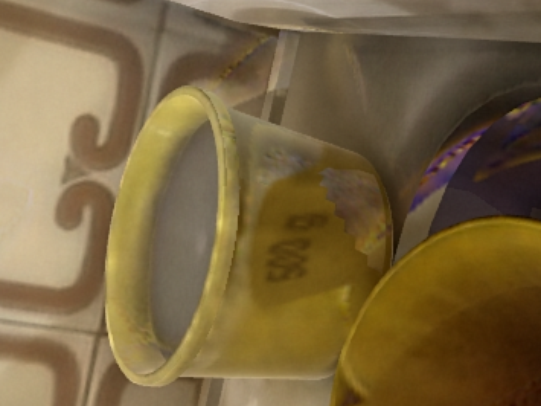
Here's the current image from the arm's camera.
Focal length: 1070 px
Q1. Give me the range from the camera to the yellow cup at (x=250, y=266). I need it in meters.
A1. 0.372

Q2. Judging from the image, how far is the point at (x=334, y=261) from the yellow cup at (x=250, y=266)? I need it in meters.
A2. 0.037

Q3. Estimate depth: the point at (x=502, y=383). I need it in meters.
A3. 0.394

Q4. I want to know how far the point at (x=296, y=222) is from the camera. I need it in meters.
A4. 0.384

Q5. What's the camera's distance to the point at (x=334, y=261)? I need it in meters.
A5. 0.392

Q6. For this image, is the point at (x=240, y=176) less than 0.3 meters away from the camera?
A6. no

